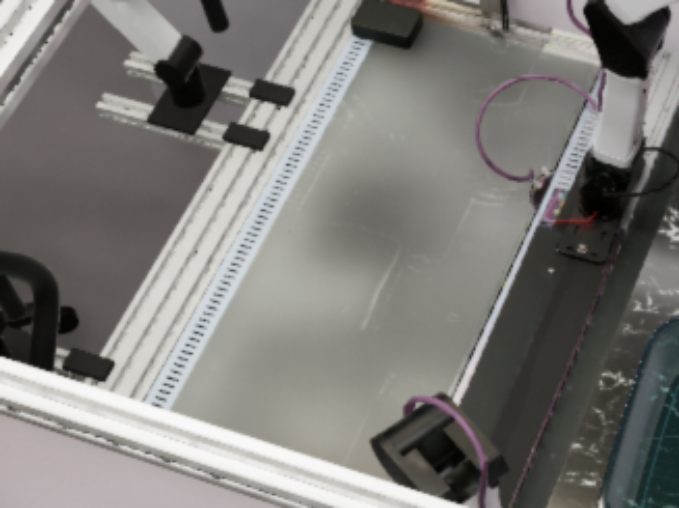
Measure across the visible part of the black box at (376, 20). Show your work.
True size ≈ 10.7 cm
Opposite edges: (353, 14), (419, 31)
Apparent size = √((419 - 353)² + (31 - 14)²) = 68 px
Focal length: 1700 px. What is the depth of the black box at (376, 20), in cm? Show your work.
Distance = focal length × true size / apparent size = 1700 × 10.7 / 68 = 267.5 cm
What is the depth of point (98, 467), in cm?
124.9
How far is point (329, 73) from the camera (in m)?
2.601
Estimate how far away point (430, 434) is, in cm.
176.9
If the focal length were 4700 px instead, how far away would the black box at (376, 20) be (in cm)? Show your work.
Distance = focal length × true size / apparent size = 4700 × 10.7 / 68 = 739.6 cm
